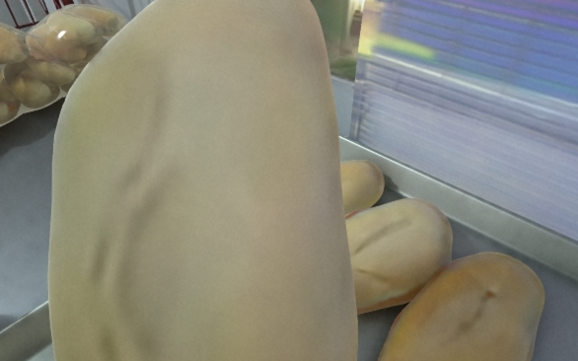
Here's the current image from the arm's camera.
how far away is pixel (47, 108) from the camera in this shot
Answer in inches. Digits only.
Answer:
20.1
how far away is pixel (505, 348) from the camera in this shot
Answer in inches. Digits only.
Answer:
8.7
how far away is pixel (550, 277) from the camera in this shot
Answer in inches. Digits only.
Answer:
11.8
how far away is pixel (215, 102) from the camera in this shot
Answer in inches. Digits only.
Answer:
2.5
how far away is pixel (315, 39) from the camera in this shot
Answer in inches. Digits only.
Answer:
3.3
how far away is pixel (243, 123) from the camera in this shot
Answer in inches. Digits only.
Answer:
2.5
